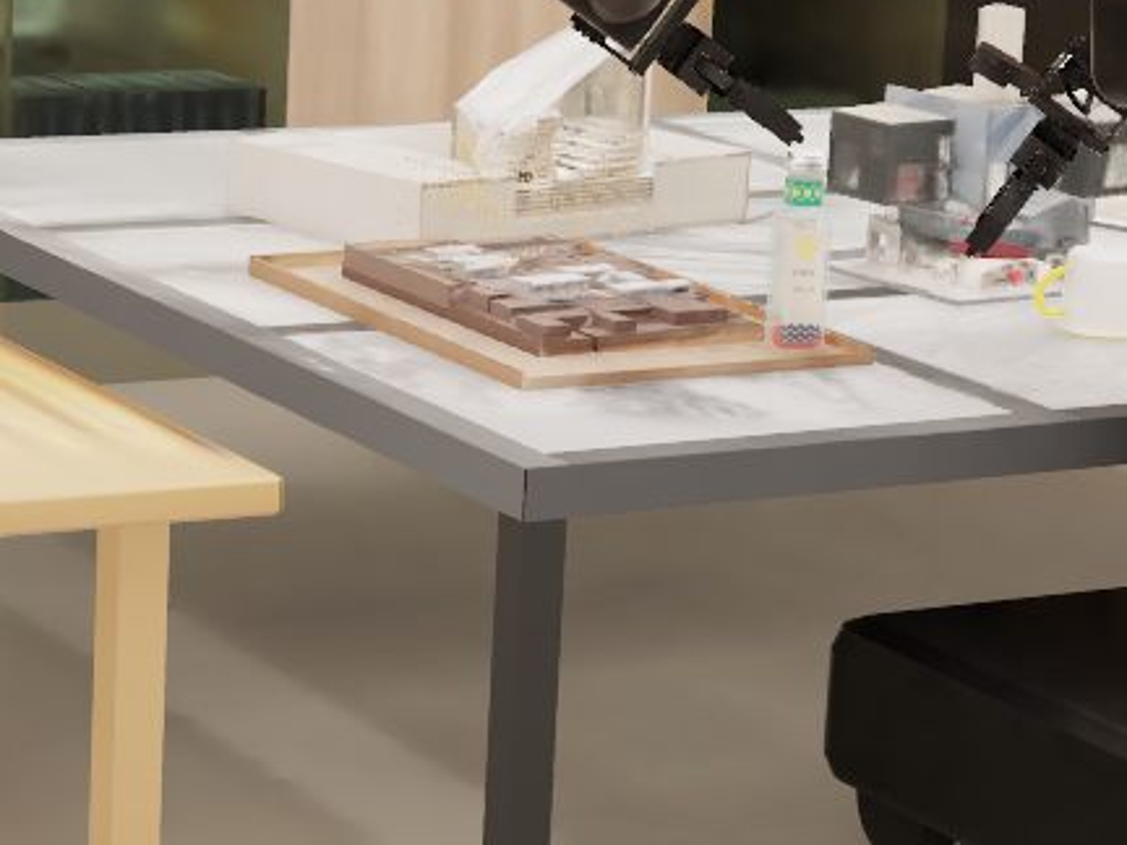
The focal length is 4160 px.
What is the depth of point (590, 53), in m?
4.938
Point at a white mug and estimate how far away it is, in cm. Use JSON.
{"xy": [1107, 311], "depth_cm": 451.7}
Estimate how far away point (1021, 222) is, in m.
4.763
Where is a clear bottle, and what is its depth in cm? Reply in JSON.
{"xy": [807, 251], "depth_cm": 430.7}
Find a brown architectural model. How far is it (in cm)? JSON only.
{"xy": [564, 282], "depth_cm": 438.1}
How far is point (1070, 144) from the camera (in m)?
4.425
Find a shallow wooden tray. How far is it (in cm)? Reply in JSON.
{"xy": [322, 269], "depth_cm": 462.2}
